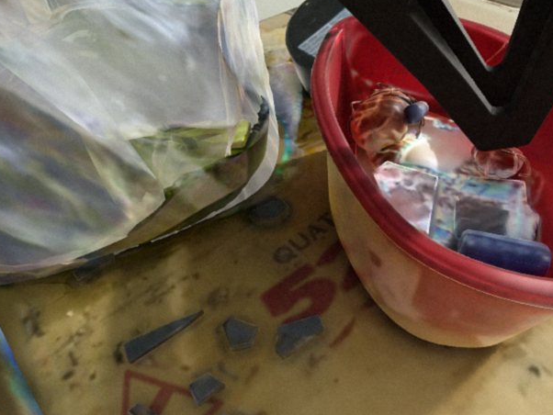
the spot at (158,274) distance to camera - 7.5 inches
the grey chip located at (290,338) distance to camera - 6.5 inches
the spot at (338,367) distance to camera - 6.2 inches
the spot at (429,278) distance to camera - 4.7 inches
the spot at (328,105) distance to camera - 6.2 inches
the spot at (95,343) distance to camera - 6.5 inches
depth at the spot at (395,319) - 6.5 inches
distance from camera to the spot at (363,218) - 5.7 inches
